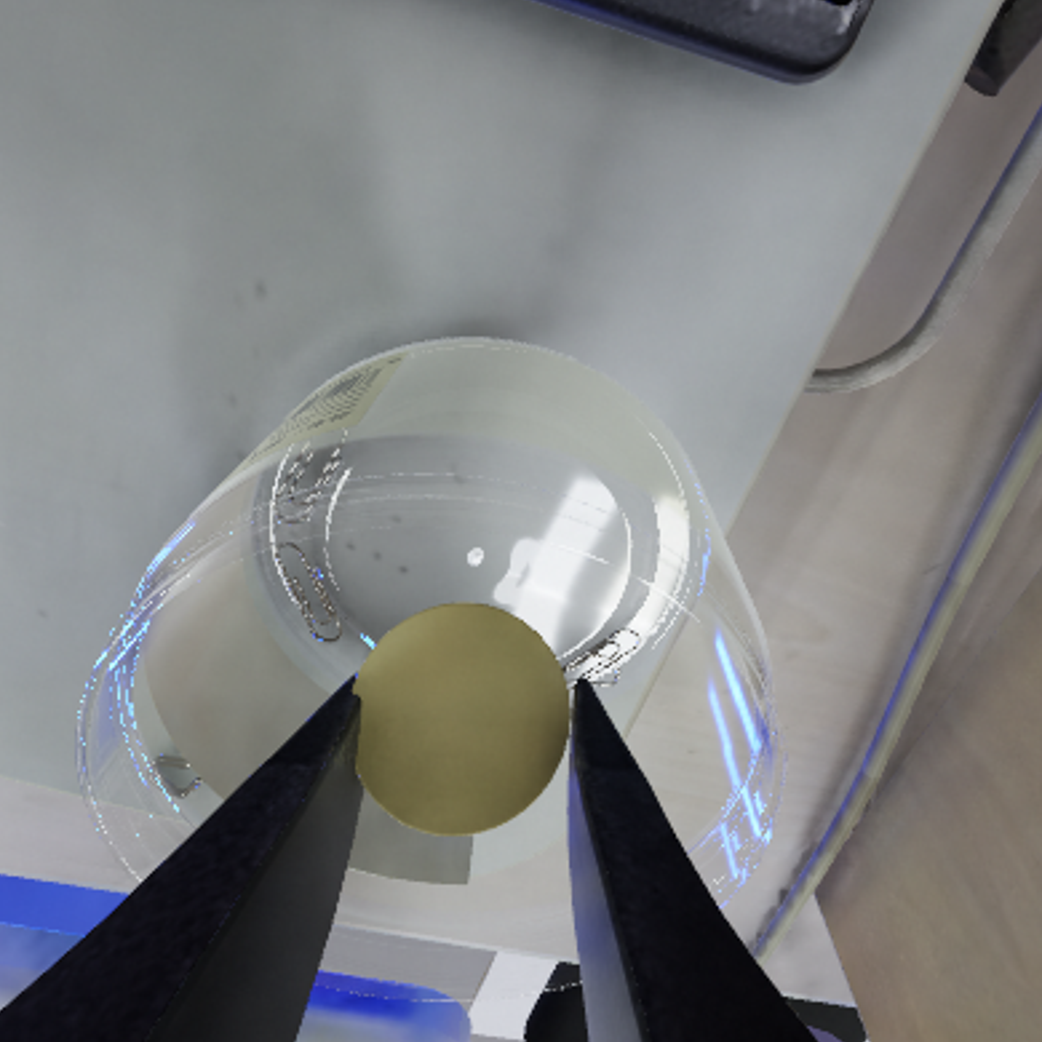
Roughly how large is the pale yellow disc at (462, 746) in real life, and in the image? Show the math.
Real span ≈ 3.2 cm
Edges: (458, 601), (466, 836)
Span in pixels = √((466 - 458)² + (836 - 601)²) = 235 px
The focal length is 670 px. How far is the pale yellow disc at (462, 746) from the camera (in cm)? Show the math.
Distance from the camera = focal length × real span / span in pixels = 670 × 3.2 / 235 = 9.1 cm
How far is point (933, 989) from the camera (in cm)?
23.7
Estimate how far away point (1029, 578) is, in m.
0.24
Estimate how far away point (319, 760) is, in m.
0.08
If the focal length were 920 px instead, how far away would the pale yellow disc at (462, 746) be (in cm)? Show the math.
Distance from the camera = focal length × real span / span in pixels = 920 × 3.2 / 235 = 12.5 cm
